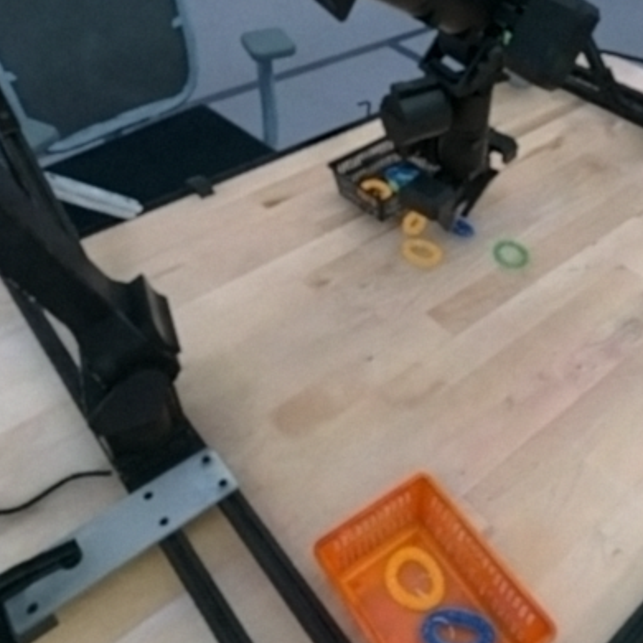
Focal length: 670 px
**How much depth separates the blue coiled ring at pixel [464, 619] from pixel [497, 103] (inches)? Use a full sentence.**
Relative to the camera, pixel [497, 103] is deeper than the blue coiled ring at pixel [464, 619] by 22.0 inches.

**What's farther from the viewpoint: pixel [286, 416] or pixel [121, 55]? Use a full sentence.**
Between pixel [286, 416] and pixel [121, 55], the one lying at greater depth is pixel [121, 55].

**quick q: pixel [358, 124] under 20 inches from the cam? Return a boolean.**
false

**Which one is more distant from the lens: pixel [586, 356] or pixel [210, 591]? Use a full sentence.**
Comparing how far pixel [586, 356] and pixel [210, 591] are from the camera, the farther is pixel [586, 356].

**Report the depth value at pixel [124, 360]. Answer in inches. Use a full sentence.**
Pixel [124, 360] appears at a camera distance of 20.5 inches.

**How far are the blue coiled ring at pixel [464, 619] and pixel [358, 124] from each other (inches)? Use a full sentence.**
The segment joining the blue coiled ring at pixel [464, 619] and pixel [358, 124] has a length of 29.9 inches.

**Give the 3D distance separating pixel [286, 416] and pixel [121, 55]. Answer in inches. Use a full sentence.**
Pixel [121, 55] lies at a distance from pixel [286, 416] of about 48.4 inches.

